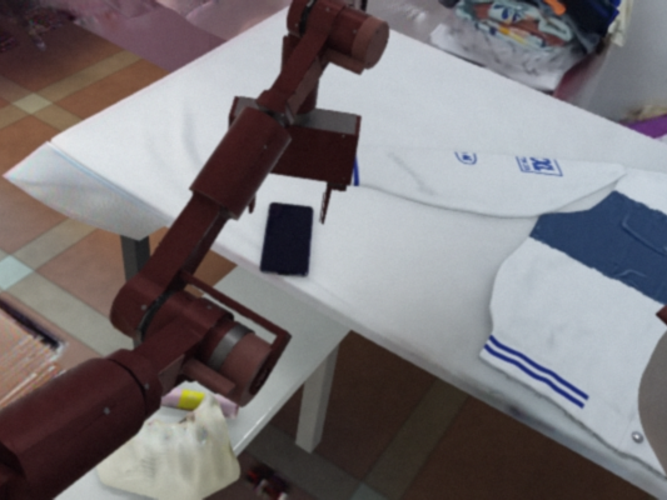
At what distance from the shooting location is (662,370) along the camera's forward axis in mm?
141

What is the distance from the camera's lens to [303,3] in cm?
78.0

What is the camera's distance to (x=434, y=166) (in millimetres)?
1315

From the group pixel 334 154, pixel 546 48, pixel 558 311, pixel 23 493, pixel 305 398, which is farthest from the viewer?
pixel 546 48

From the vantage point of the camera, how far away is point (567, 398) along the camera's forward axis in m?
0.98

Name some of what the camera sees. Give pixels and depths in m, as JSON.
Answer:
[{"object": "black phone", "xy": [293, 260], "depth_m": 1.109}, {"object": "folded patterned garment", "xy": [539, 23], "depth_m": 1.755}]

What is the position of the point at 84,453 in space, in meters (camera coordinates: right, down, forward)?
(-0.175, 0.143, 0.520)

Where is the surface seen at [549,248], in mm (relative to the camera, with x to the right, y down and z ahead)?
(359, -3, 1199)

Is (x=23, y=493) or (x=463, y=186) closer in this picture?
(x=23, y=493)

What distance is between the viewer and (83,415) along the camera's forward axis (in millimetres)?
526

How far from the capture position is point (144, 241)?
1452mm

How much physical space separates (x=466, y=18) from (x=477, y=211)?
0.80 meters

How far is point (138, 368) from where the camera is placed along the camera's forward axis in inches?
23.38

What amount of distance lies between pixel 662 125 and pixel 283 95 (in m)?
1.51

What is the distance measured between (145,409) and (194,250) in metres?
0.19

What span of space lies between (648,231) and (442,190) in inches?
14.55

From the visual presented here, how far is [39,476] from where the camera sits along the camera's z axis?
1.580 ft

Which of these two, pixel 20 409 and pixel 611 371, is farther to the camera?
pixel 611 371
